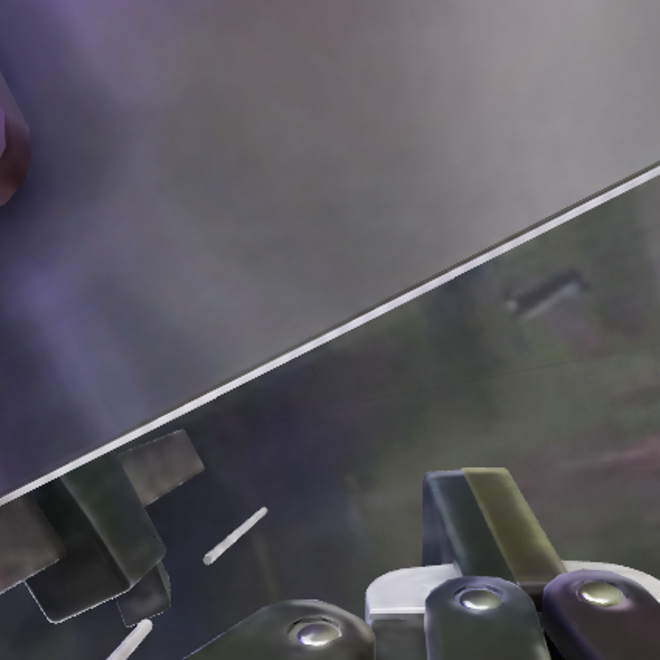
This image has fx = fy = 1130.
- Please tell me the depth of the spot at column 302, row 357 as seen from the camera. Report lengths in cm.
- Close to 97.3 centimetres.
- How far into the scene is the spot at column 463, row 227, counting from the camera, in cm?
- I'd say 18.1 centimetres.
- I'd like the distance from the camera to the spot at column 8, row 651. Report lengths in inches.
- Approximately 38.4 inches.
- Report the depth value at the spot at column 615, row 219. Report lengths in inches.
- Close to 38.0 inches.
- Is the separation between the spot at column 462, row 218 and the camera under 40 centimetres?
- yes
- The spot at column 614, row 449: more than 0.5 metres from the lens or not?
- yes
